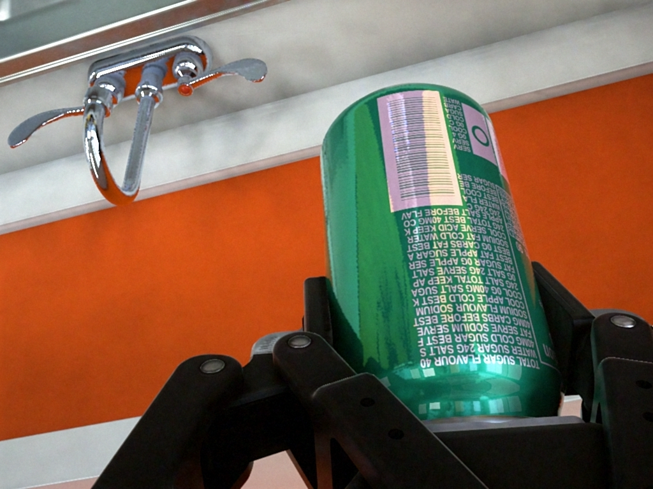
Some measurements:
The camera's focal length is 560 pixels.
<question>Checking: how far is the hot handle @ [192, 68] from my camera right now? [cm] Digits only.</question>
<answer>63.6</answer>
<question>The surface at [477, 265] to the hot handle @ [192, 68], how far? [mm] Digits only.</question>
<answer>578</answer>
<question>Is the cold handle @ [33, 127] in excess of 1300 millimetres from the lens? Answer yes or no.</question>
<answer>no</answer>
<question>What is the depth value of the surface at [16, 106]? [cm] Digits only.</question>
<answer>70.2</answer>
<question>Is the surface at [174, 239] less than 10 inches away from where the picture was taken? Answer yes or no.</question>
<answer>no</answer>
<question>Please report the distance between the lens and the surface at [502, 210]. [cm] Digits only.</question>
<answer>14.4</answer>
